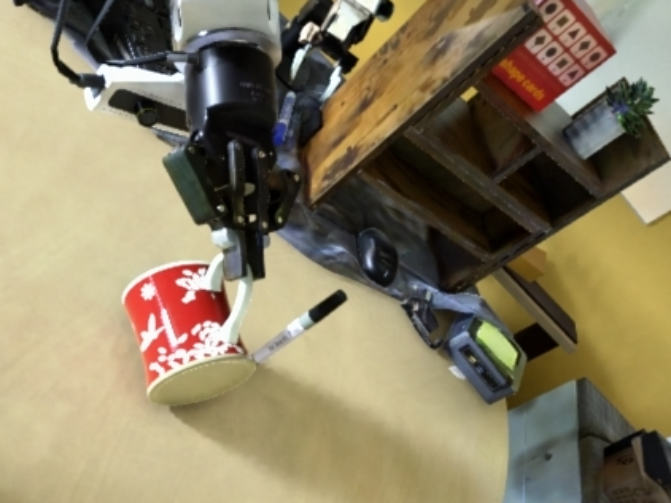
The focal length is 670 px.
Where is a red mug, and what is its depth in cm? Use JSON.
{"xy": [188, 306], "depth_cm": 54.7}
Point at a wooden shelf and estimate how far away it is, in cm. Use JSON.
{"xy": [396, 128], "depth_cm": 81.1}
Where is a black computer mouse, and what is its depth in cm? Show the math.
Pixel: (374, 247)
Endpoints: (365, 231), (392, 284)
Apparent size = √((392 − 365)² + (284 − 231)²) = 59 px
Real size ≈ 8.7 cm
Distance = focal length × real size / apparent size = 670 × 8.7 / 59 = 98.8 cm
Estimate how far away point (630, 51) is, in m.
1.55
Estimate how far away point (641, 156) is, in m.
0.89
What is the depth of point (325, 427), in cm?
72.2
